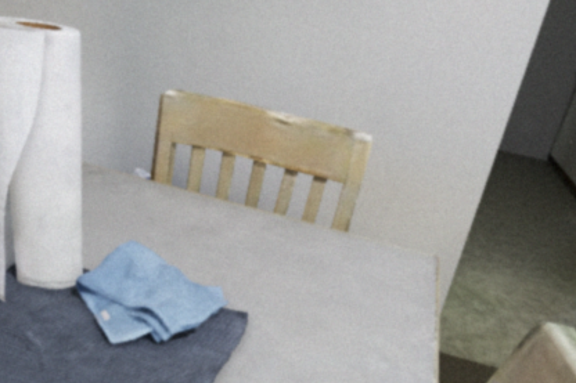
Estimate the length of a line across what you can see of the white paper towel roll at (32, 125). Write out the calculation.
Actual size ≈ 28.0 cm
Endpoints: (27, 19), (42, 287)
Apparent size = √((42 - 27)² + (287 - 19)²) = 268 px
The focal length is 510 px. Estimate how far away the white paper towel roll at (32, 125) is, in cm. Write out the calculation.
Depth = focal length · actual size / apparent size = 510 · 28.0 / 268 = 53.3 cm
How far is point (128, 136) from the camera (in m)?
1.840
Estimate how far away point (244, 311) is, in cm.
62.0
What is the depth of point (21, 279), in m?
0.580
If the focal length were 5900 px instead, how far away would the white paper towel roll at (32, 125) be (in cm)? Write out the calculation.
Depth = focal length · actual size / apparent size = 5900 · 28.0 / 268 = 616.4 cm
